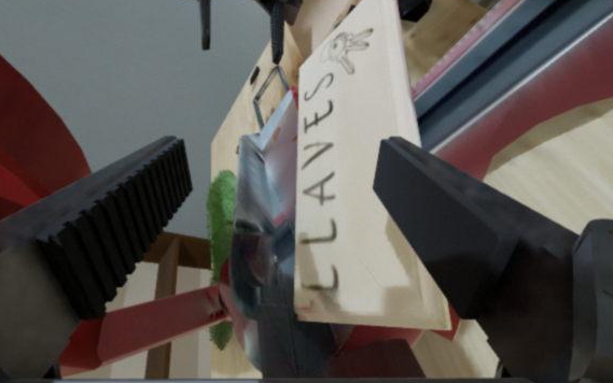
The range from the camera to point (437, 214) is 6.3 cm.
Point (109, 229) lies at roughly 5.4 cm from the camera.
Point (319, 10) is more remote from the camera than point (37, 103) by 43.2 cm.
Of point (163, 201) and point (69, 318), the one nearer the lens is point (69, 318).
